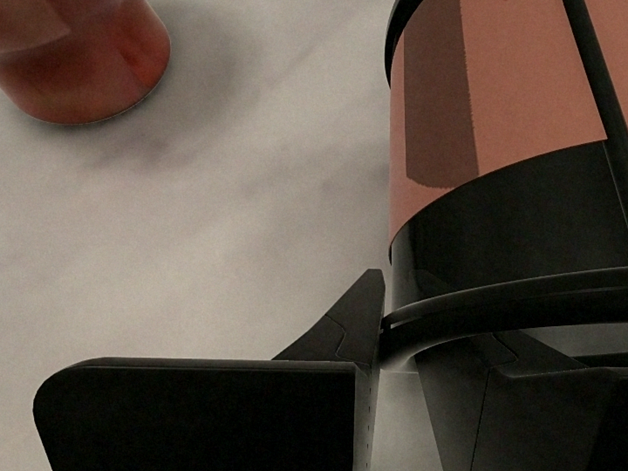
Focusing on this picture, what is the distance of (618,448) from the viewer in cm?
3.3

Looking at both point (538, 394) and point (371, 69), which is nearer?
point (538, 394)

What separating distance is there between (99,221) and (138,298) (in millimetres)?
38

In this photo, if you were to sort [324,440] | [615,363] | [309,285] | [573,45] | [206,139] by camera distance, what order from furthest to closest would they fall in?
[206,139], [309,285], [615,363], [573,45], [324,440]

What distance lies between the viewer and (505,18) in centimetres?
7.6

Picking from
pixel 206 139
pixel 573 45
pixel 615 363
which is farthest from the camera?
pixel 206 139

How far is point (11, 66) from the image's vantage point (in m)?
0.154

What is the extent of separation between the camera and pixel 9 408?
142 mm

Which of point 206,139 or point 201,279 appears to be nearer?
point 201,279

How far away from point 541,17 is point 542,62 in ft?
0.038

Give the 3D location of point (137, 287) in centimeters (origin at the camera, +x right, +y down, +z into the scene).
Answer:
(-6.4, 1.9, 15.3)

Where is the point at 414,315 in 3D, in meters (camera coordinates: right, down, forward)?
(0.017, 0.013, 0.065)

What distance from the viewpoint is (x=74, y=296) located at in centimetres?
15.4

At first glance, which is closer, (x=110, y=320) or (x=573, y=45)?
(x=573, y=45)

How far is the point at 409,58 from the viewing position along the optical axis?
10.0 cm

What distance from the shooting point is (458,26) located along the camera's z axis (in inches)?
3.34

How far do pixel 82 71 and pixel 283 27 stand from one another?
0.090 m

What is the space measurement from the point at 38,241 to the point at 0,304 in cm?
2.5

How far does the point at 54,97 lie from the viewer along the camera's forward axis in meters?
0.167

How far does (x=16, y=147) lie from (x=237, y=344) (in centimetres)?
13.1

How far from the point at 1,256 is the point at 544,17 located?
193 mm

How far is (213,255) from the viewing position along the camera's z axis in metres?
0.154

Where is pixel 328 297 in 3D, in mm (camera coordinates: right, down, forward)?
(6, 23, 143)
